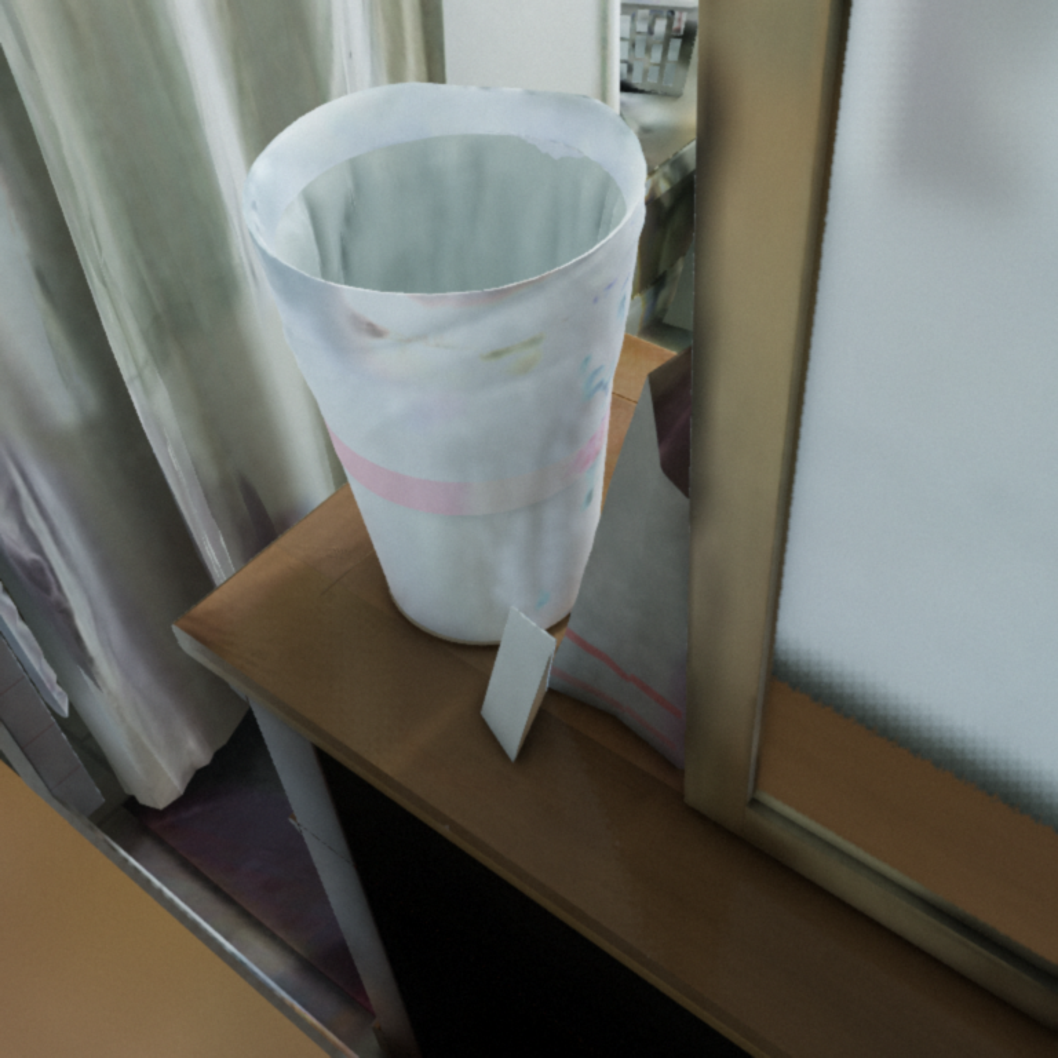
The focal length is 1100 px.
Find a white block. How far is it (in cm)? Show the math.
Location: (521, 644)
Opposite edges: (490, 678), (545, 693)
Span in pixels = √((545 - 490)² + (693 - 678)²) = 57 px
Physical span ≈ 3.8 cm
Distance = focal length × physical span / span in pixels = 1100 × 3.8 / 57 = 73.3 cm
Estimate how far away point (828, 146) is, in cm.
34.3
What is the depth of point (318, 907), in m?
1.61
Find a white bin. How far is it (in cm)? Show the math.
Location: (405, 267)
Opposite edges: (417, 626), (451, 85)
Span in pixels = √((451 - 417)² + (626 - 85)²) = 542 px
Physical span ≈ 37.1 cm
Distance = focal length × physical span / span in pixels = 1100 × 37.1 / 542 = 75.3 cm
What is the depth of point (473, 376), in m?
0.60
